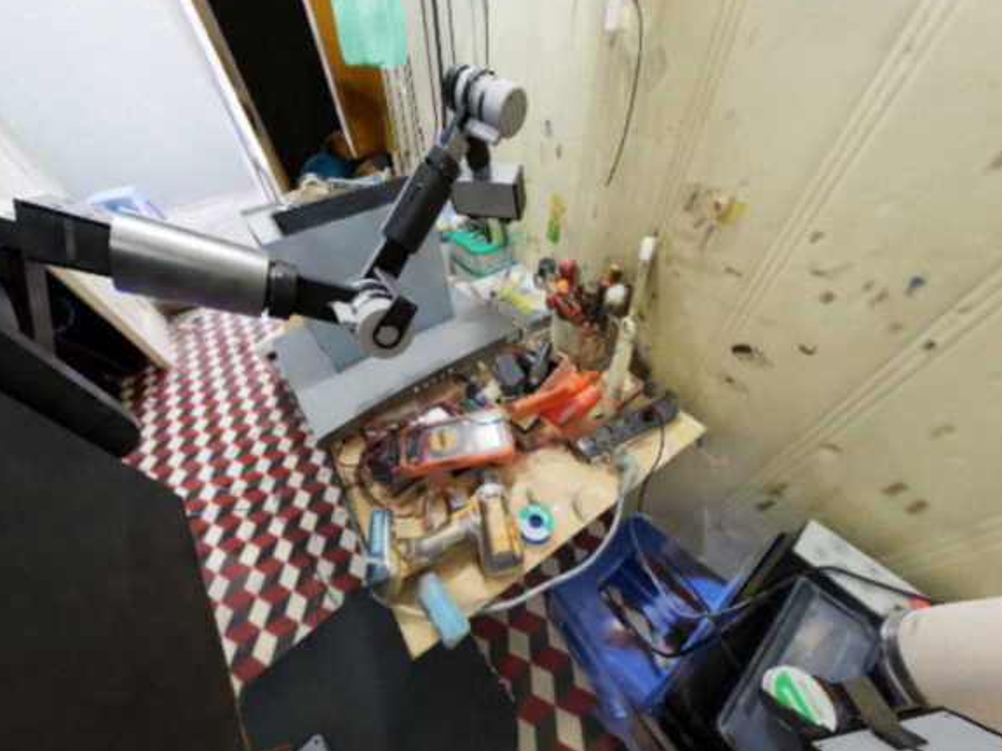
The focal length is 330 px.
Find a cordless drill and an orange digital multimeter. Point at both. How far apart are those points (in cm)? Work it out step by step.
Cordless drill: at (385, 554), depth ≈ 44.9 cm
Orange digital multimeter: at (448, 450), depth ≈ 54.1 cm
Difference in the image plane ≈ 14.9 cm
Depth difference = 54.1 − 44.9 = 9.2 cm
Total distance = √(difference in the image plane² + depth difference²) = √(14.9² + 9.2²) = 17.5 cm
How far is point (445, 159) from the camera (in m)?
0.462
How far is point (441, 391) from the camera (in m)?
0.733
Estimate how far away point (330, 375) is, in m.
0.737
